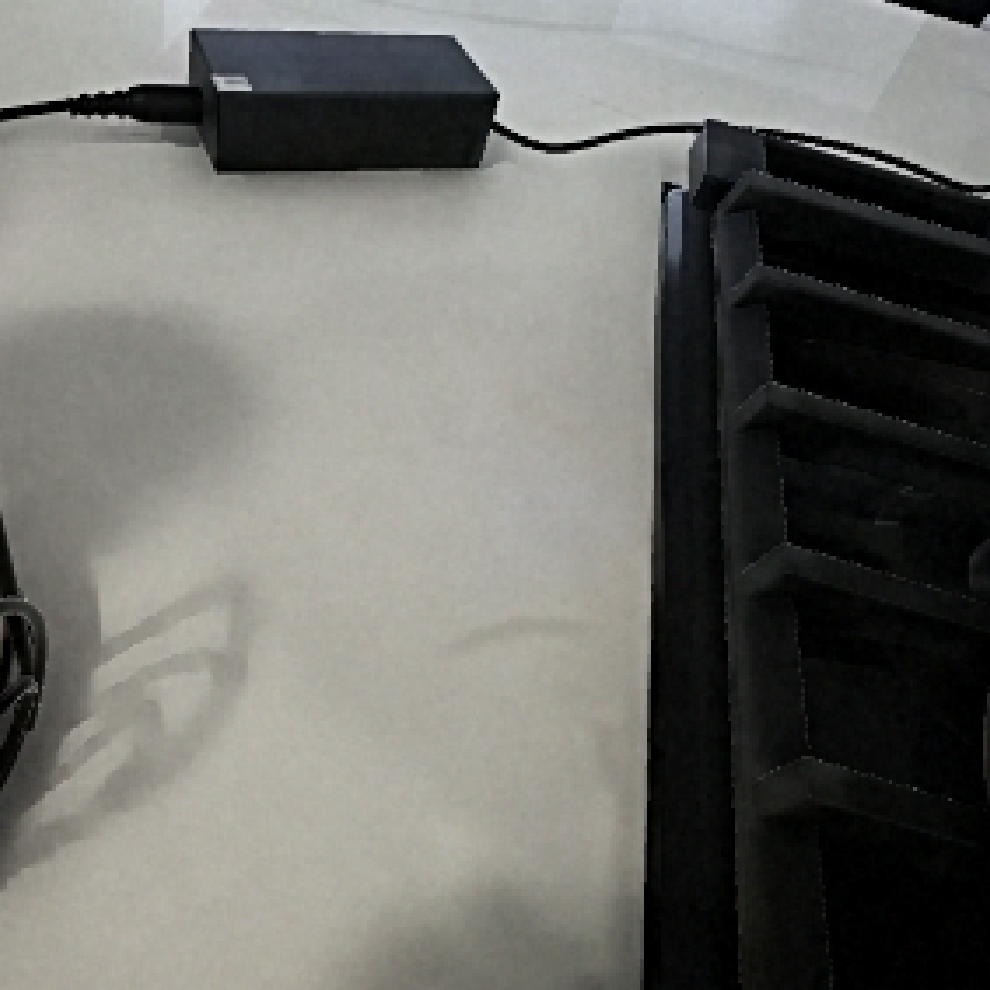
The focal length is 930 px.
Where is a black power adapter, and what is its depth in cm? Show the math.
Location: (376, 92)
Edge pixels: (203, 101), (496, 101)
Size in the image = 496 - 203 = 293 px
Real size ~ 11.0 cm
Distance = focal length * real size / size in the image = 930 * 11.0 / 293 = 34.9 cm
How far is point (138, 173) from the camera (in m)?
0.329
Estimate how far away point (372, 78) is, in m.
0.339
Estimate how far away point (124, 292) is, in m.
0.287
